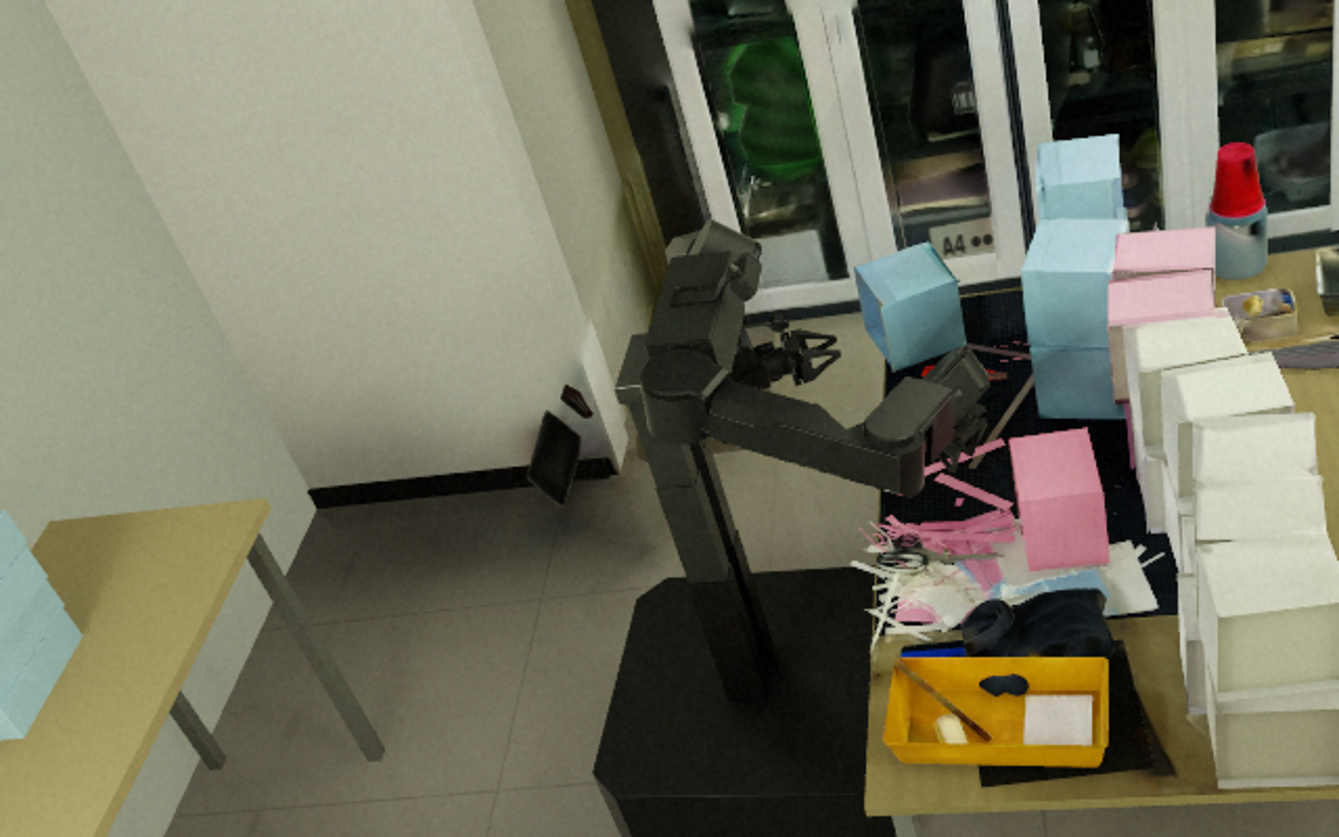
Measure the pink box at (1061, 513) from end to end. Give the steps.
Real size ≈ 21.3 cm
Edge pixels: (1050, 433), (1069, 566)
Apparent size = √((1069 - 1050)² + (566 - 433)²) = 134 px
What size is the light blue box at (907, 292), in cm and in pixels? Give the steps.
Real size ≈ 21.5 cm
Edge pixels: (894, 253), (930, 357)
Apparent size = √((930 - 894)² + (357 - 253)²) = 110 px
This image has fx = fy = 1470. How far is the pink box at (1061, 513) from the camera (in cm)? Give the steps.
Depth = focal length × real size / apparent size = 1470 × 21.3 / 134 = 233.7 cm
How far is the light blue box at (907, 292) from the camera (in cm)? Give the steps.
Depth = focal length × real size / apparent size = 1470 × 21.5 / 110 = 287.3 cm
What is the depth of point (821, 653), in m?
3.073
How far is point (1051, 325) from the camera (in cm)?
250.5
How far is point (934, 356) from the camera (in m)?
2.850
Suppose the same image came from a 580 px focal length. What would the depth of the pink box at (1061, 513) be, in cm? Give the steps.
Depth = focal length × real size / apparent size = 580 × 21.3 / 134 = 92.2 cm
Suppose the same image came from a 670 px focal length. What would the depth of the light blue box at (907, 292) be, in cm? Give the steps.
Depth = focal length × real size / apparent size = 670 × 21.5 / 110 = 131.0 cm
